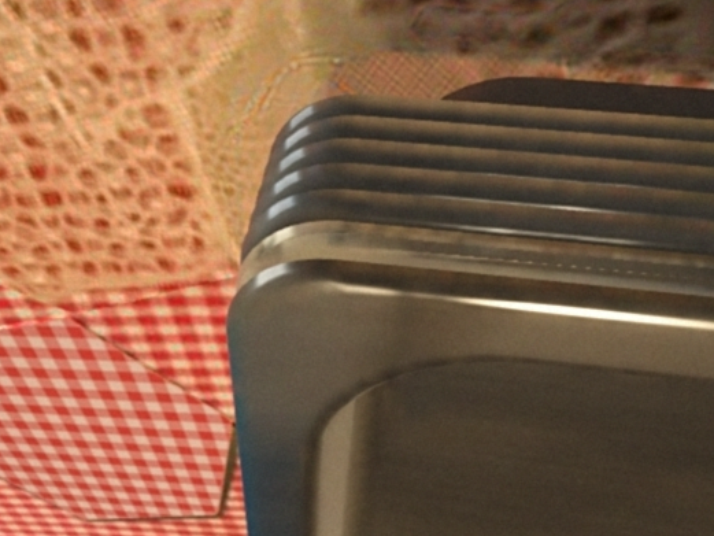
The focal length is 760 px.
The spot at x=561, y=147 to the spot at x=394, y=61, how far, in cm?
about 7.6 centimeters
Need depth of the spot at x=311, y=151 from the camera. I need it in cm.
about 13.6 centimeters
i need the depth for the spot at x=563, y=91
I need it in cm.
about 19.1 centimeters
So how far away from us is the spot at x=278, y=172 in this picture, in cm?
about 13.9 centimeters
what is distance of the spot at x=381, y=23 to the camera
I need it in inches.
about 7.8 inches
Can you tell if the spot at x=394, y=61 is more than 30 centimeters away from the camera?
nope
